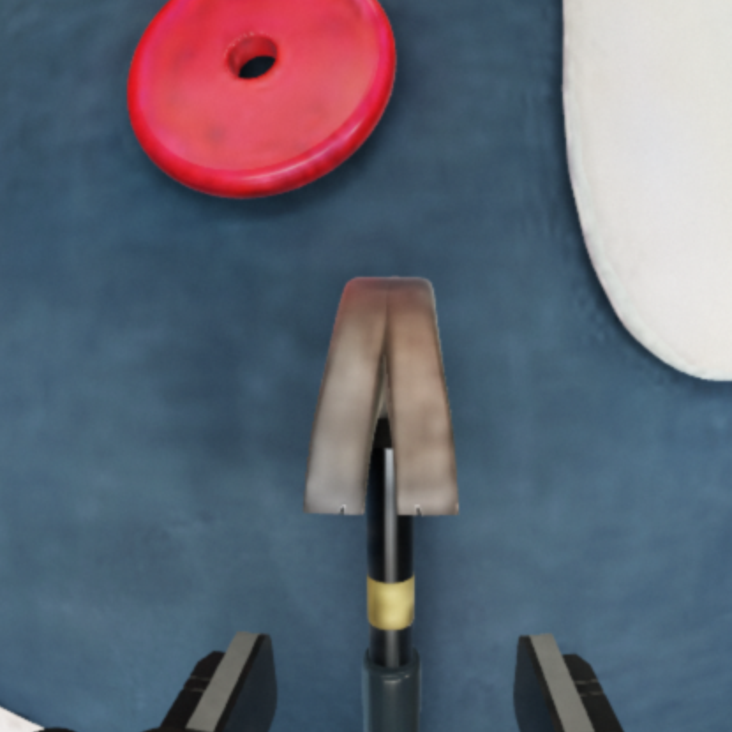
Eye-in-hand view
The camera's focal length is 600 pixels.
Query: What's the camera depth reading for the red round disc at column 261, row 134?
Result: ~178 mm
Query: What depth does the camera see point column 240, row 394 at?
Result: ~194 mm
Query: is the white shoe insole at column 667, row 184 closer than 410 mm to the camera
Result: yes
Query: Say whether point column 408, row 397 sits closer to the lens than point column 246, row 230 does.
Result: yes
